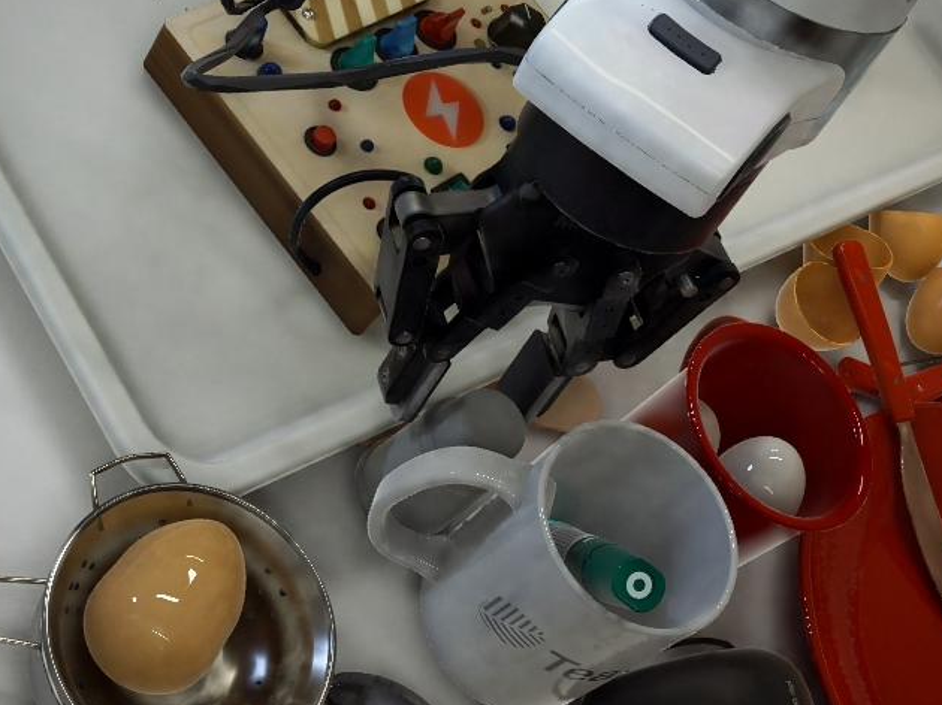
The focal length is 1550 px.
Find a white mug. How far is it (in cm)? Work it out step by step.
Location: (550, 640)
Edges: (423, 618), (698, 464)
Span in pixels = √((698 - 423)² + (618 - 464)²) = 315 px
Real span ≈ 11.9 cm
Depth = focal length · real span / span in pixels = 1550 · 11.9 / 315 = 58.6 cm
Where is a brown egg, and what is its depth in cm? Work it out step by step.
Location: (184, 571)
Edges: (108, 676), (234, 536)
Span in pixels = √((234 - 108)² + (676 - 536)²) = 188 px
Real span ≈ 6.0 cm
Depth = focal length · real span / span in pixels = 1550 · 6.0 / 188 = 49.5 cm
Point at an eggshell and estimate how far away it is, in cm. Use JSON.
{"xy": [935, 315], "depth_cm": 79.6}
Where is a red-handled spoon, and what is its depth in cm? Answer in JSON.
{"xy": [929, 386], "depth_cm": 77.8}
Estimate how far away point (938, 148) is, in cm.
91.3
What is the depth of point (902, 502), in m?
0.74
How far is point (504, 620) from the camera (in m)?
0.55
